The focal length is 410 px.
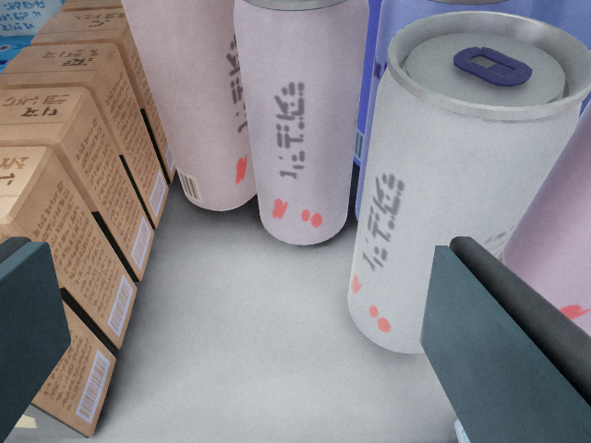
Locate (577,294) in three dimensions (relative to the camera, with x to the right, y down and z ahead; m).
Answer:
(0.111, 0.029, 0.169)

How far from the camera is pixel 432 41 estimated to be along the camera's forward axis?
12.7 centimetres

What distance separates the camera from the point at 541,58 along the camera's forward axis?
11.8 cm

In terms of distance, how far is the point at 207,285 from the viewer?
23.4cm

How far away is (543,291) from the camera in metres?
0.179

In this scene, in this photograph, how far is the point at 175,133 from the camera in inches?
8.60

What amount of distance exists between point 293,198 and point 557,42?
0.124 m

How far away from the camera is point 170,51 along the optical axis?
0.590 ft

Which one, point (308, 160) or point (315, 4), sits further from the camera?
point (308, 160)

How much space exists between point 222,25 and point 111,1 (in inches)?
4.13

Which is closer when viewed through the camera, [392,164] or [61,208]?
[392,164]

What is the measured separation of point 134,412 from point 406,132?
174 mm

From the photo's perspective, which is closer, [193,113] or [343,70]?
[343,70]

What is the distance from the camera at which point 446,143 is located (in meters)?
0.107

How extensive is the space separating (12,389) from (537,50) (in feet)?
0.480

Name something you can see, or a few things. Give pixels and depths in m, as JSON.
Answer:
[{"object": "white can", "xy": [459, 140], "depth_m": 0.105}, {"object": "pale pink can", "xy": [286, 48], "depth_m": 0.151}]

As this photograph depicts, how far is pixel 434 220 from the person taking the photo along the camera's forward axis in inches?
4.99

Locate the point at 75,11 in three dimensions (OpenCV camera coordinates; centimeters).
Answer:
(-12.7, -12.1, 23.0)
